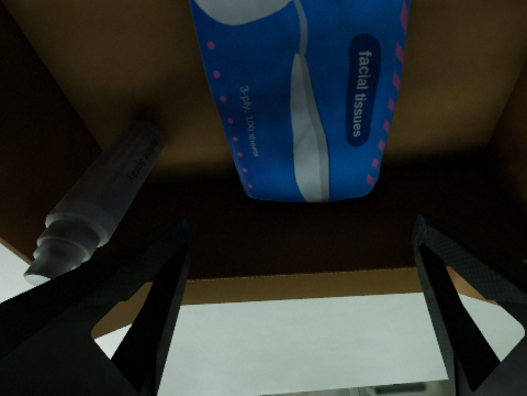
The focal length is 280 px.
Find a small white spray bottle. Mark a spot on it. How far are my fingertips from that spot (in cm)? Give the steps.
Where the fingertips would meet: at (304, 231), depth ≈ 11.9 cm
Small white spray bottle: at (92, 209), depth ≈ 13.3 cm
Forward = object depth - fingertip depth = 13.3 - 11.9 = 1.4 cm
Right of the fingertips ≈ -10.1 cm
Down from the fingertips ≈ -0.9 cm
Straight-line distance = √(forward² + right² + down²) = √(1.4² + (-10.1)² + (-0.9)²) = 10.2 cm
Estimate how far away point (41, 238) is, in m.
0.122
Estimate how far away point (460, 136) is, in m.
0.204
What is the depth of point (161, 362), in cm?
9.5
